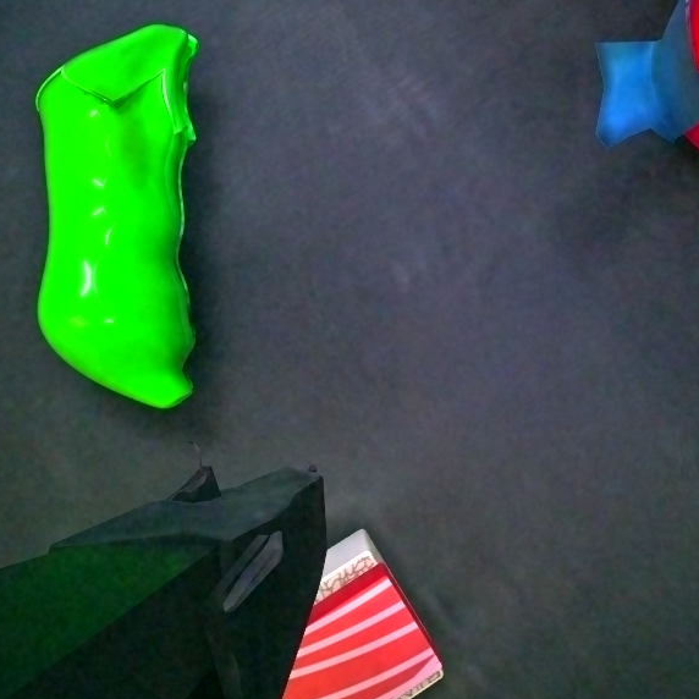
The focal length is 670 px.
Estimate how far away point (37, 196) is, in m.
0.17
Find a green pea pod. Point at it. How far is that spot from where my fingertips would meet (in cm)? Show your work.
Where the fingertips would meet: pixel (548, 480), depth ≈ 8.2 cm
Green pea pod: pixel (84, 314), depth ≈ 13.7 cm
Ahead = object depth − fingertip depth = 13.7 − 8.2 = 5.5 cm
Right of the fingertips ≈ -8.5 cm
Down from the fingertips ≈ -2.3 cm
Total distance = √(ahead² + right² + down²) = √(5.5² + (-8.5)² + (-2.3)²) = 10.4 cm
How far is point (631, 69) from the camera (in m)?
0.20
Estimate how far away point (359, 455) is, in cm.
18.3
